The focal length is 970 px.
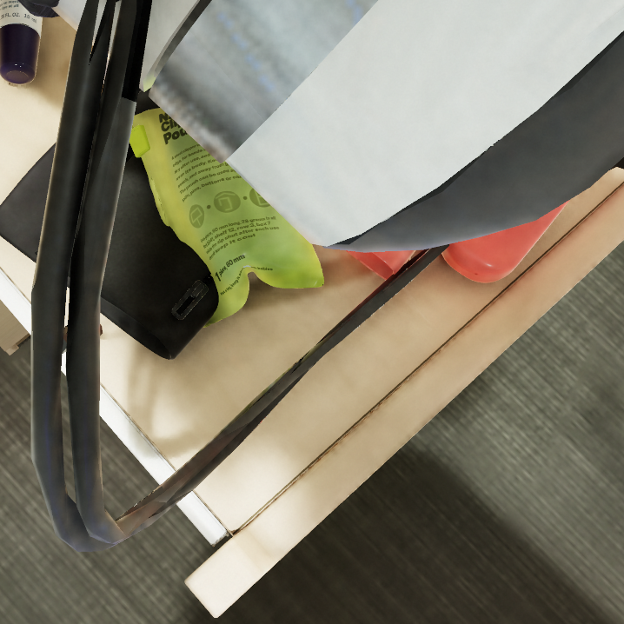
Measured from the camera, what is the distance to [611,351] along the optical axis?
115.1 cm

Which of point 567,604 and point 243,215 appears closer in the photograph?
point 243,215

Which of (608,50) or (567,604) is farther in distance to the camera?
(567,604)

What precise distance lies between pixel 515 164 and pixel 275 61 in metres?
0.04

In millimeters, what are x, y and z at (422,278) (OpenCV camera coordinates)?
(49, -15, 425)

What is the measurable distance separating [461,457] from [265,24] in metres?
0.99

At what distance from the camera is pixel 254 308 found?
41.6cm

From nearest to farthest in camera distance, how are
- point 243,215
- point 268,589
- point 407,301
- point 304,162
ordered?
point 304,162 < point 243,215 < point 407,301 < point 268,589

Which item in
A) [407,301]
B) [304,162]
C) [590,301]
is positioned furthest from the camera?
[590,301]

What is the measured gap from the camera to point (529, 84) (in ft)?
0.49

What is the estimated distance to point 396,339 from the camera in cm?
41.7

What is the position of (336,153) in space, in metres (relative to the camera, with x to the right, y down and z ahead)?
(0.004, -0.026, 0.159)

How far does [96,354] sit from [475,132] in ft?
0.22

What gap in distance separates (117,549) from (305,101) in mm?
964

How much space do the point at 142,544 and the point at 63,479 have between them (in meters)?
0.93

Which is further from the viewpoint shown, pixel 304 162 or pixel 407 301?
pixel 407 301

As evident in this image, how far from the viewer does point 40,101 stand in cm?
43.7

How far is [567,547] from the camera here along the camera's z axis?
1.08 metres

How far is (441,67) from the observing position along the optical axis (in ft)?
0.48

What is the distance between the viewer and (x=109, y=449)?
42.44 inches

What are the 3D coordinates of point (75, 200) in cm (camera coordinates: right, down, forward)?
(-3.4, -1.6, 14.0)

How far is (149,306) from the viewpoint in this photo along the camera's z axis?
391 mm

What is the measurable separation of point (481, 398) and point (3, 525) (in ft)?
1.80
